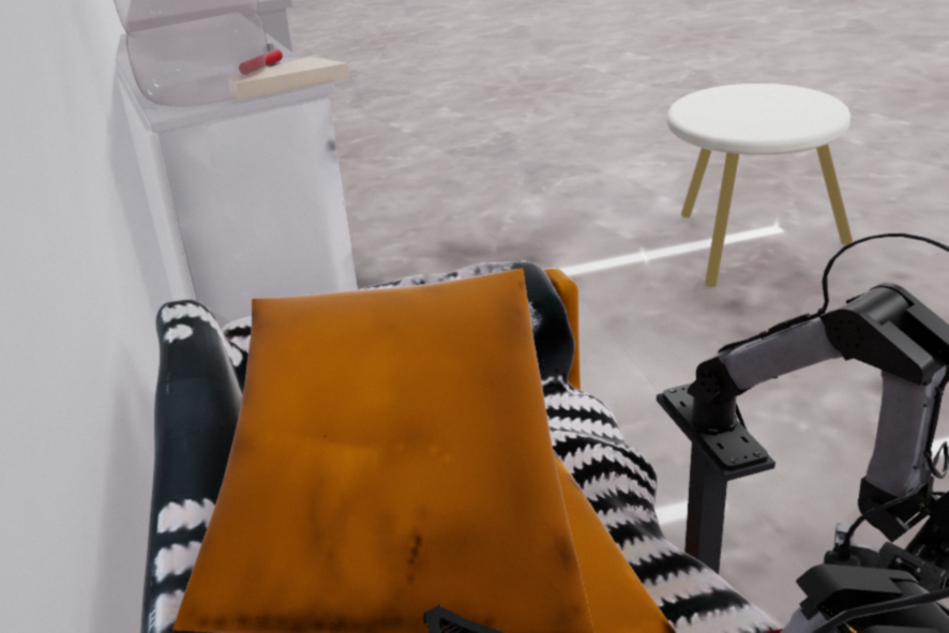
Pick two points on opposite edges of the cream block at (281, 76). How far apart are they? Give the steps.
Physical size ~ 22.8 cm
Edge pixels: (234, 85), (348, 64)
Size in the image = sqrt((348 - 234)**2 + (85 - 64)**2) = 116 px
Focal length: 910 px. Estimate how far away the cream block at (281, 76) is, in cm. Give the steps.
Depth = focal length * physical size / size in the image = 910 * 22.8 / 116 = 178.9 cm
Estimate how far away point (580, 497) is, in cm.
114.0
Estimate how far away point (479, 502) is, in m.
0.90
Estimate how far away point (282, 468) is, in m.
0.94
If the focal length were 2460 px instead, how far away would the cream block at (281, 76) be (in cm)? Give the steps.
Depth = focal length * physical size / size in the image = 2460 * 22.8 / 116 = 483.5 cm
